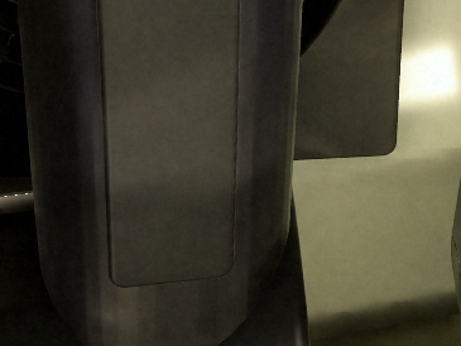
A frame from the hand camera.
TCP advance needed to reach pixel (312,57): 0.028 m.
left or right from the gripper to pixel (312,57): Right.
